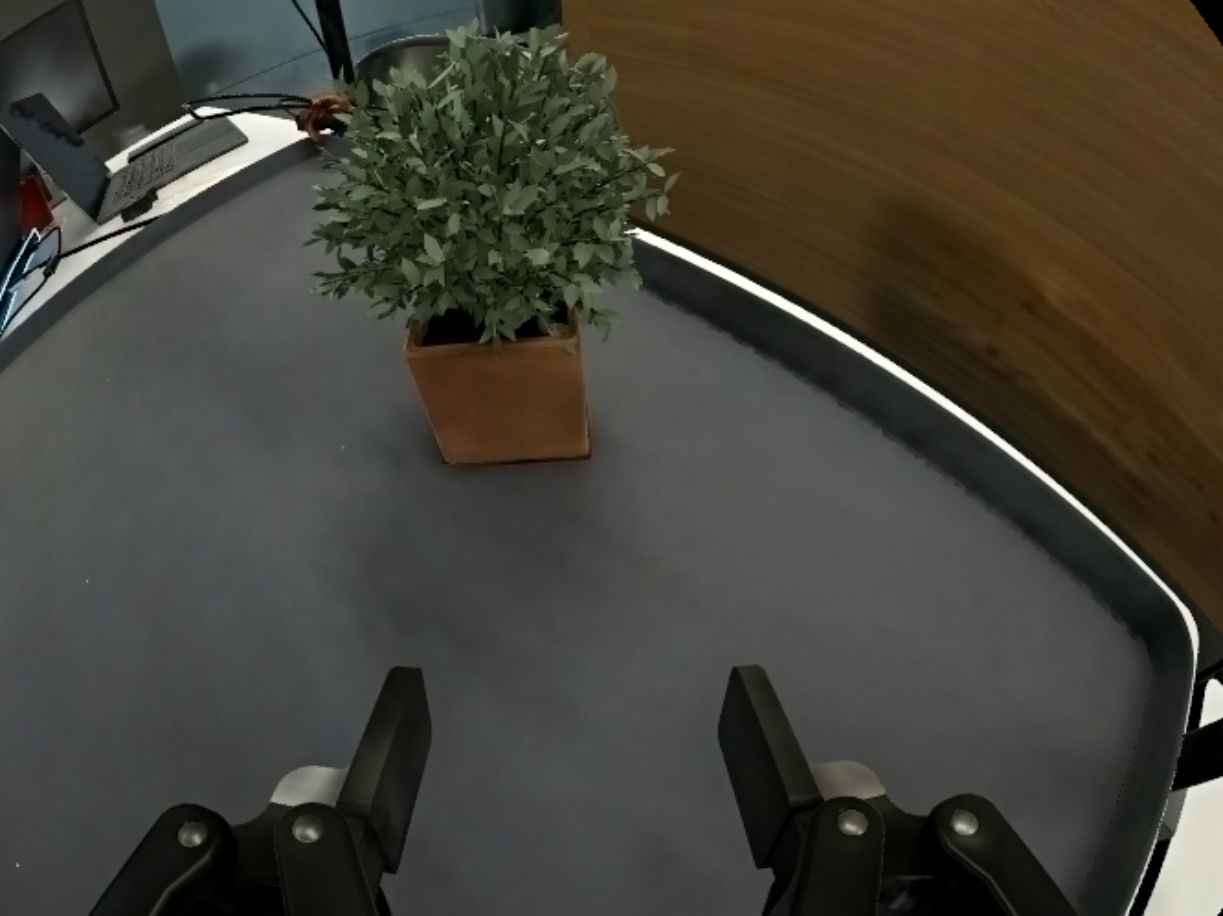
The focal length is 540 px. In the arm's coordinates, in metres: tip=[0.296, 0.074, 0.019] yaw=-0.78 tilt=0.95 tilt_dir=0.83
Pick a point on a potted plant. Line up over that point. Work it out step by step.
Potted plant: pixel (493, 362)
Going straight down, the gripper lands at: (583, 726)
Offset right in the image ≈ -0.024 m
Offset up in the image ≈ 0.092 m
Image right, in the arm's axes = (cos(yaw), sin(yaw)) = (cos(-0.78), sin(-0.78)) = (0.711, -0.703)
Image up, in the arm's axes = (-sin(yaw), cos(yaw)) = (0.703, 0.711)
Move = offset right × image right + offset up × image up = -0.024 × (0.711, -0.703) + 0.092 × (0.703, 0.711) = (0.048, 0.082) m
Target = tip + move = (0.296, 0.074) + (0.048, 0.082) = (0.344, 0.156) m
Distance to move = √(0.048² + 0.082²) = 0.095 m
Lined up to begin with (within 0.02 m)? 0.095 ≥ 0.02, so no
